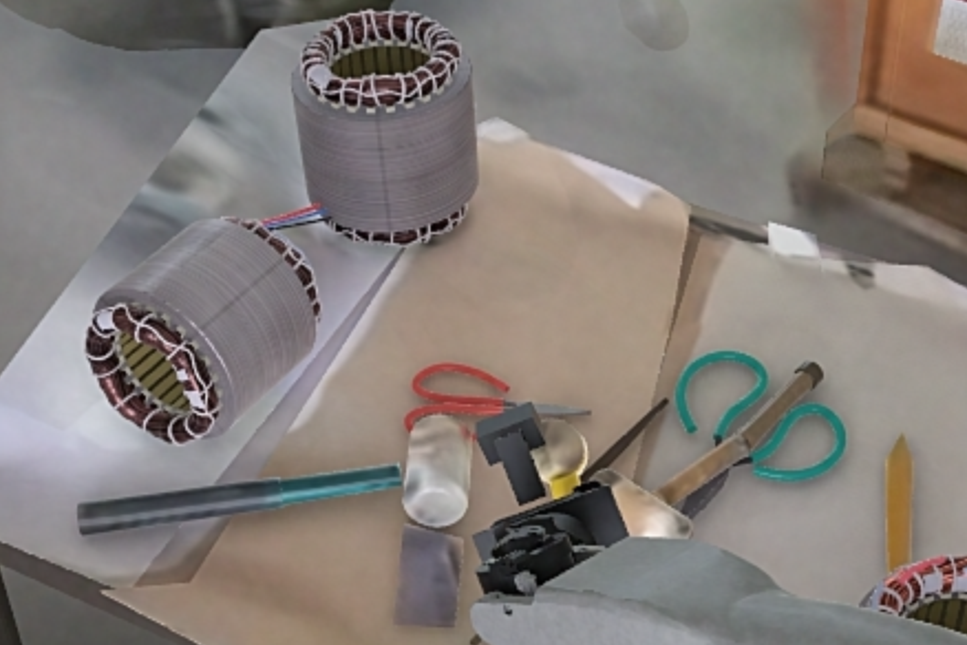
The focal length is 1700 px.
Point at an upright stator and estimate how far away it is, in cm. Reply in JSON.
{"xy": [385, 175], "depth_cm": 150.8}
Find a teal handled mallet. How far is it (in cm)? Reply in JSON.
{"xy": [254, 493], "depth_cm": 130.8}
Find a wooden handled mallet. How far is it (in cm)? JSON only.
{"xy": [641, 513], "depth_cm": 127.2}
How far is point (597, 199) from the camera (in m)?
1.637
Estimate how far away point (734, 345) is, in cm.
147.6
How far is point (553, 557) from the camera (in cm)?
102.7
